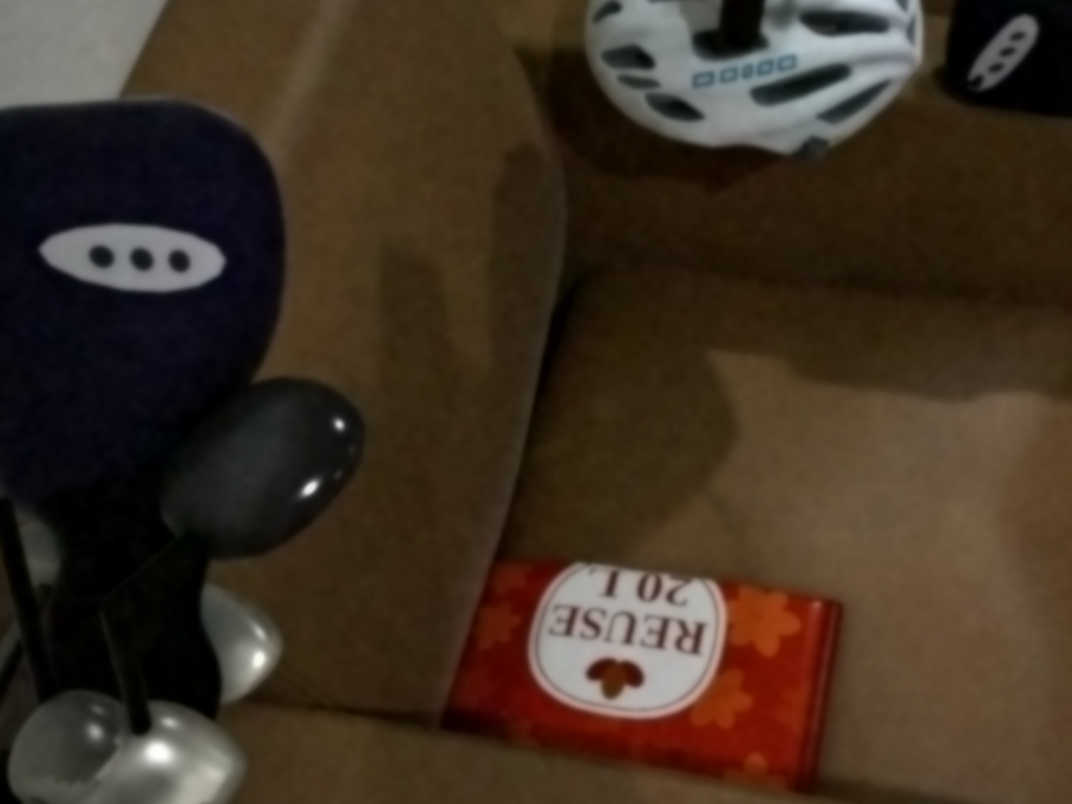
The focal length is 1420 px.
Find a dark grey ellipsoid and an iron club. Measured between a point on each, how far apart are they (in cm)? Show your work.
Dark grey ellipsoid: at (223, 479), depth ≈ 59.0 cm
Iron club: at (72, 746), depth ≈ 60.7 cm
Offset in the image plane ≈ 13.6 cm
Depth offset = 60.7 - 59.0 = 1.7 cm
Total distance = √(offset in the image plane² + depth offset²) = √(13.6² + 1.7²) = 13.7 cm
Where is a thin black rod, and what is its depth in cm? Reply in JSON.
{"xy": [4, 510], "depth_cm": 54.8}
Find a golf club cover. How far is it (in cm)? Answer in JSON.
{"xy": [1038, 51], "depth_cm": 108.9}
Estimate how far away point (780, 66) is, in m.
0.96
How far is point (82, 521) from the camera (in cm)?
61.6
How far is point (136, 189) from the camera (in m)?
0.60
